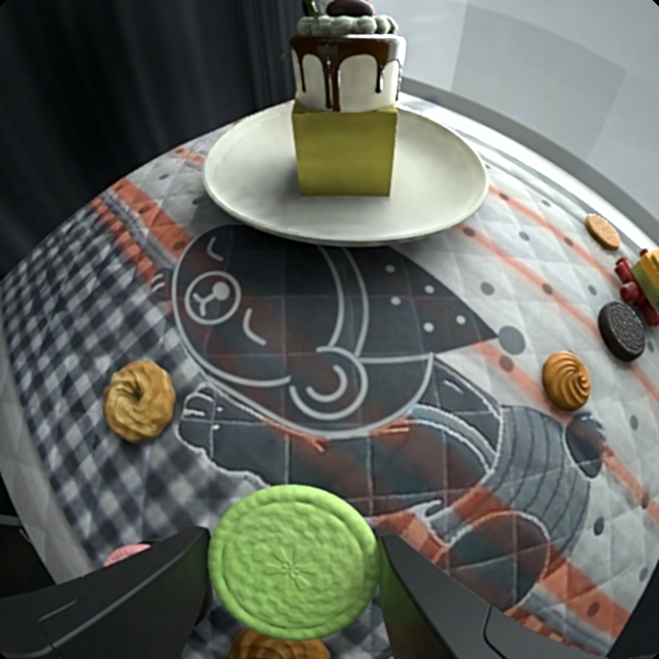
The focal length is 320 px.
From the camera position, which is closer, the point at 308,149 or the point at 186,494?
the point at 186,494

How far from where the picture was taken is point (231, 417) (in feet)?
0.424

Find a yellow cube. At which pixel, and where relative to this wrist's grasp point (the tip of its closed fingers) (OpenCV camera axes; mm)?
(368, 165), offset (34, -152, 109)

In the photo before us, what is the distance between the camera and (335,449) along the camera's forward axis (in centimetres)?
12.3

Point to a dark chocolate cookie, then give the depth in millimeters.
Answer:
(622, 337), 137 millimeters

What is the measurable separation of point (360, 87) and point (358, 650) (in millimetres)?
254

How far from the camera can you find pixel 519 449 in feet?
0.394

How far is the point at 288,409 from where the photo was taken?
132 millimetres

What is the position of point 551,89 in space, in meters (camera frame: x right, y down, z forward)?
(0.268, -0.291, 0.238)

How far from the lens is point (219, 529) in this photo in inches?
2.41

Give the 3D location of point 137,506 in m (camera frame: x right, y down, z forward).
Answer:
(-0.084, 0.078, 0.107)

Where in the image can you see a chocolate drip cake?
[327,71]

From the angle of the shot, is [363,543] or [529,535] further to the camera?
[529,535]

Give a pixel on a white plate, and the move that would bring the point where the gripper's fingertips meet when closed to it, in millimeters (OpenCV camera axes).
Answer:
(234, 165), offset (-58, -173, 139)

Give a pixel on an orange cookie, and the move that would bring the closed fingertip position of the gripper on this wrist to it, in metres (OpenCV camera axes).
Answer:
(567,382), offset (0.128, -0.028, 0.060)

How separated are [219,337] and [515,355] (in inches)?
5.87

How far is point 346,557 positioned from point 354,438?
0.067 m

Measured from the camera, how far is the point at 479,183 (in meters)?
0.178

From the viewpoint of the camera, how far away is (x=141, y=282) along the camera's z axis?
0.167m

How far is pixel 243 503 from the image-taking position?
0.214ft

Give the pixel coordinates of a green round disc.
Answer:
(302,584)

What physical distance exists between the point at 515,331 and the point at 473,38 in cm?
39.8

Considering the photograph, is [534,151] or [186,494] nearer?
[186,494]
